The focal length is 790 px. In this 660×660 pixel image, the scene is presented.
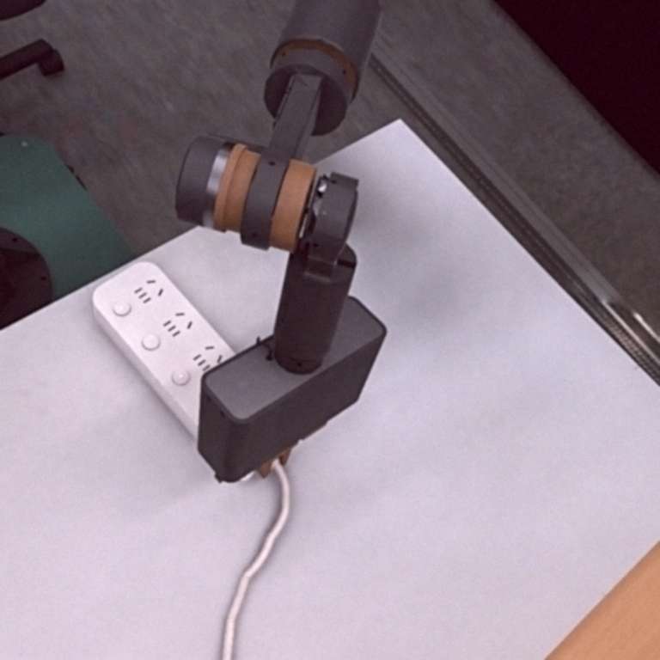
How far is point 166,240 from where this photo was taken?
5.233ft

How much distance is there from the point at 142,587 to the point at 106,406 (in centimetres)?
15.7

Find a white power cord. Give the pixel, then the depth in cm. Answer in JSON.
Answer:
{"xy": [229, 622], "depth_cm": 61.0}

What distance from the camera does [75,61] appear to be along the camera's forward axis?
5.814ft

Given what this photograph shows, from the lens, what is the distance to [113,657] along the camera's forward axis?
59.2 cm

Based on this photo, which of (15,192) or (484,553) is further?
(15,192)

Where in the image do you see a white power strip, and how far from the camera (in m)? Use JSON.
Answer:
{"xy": [161, 318], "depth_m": 0.694}

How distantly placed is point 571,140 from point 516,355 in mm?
1310

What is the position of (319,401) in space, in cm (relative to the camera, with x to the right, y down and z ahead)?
(-0.8, 5.2, 57.5)

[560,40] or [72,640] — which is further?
[560,40]

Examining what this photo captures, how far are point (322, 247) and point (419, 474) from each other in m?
0.329

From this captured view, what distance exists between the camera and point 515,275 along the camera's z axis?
82.1cm

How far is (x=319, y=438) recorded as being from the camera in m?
0.701

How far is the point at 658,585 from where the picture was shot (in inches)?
28.01

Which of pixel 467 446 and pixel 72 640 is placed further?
pixel 467 446

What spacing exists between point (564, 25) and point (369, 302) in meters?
1.448

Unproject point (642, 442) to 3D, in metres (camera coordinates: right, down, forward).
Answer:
(0.300, 0.108, 0.755)

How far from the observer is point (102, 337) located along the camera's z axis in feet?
2.332

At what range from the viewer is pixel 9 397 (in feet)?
2.200

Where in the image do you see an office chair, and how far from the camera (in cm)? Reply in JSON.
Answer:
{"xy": [22, 58], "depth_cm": 163.2}
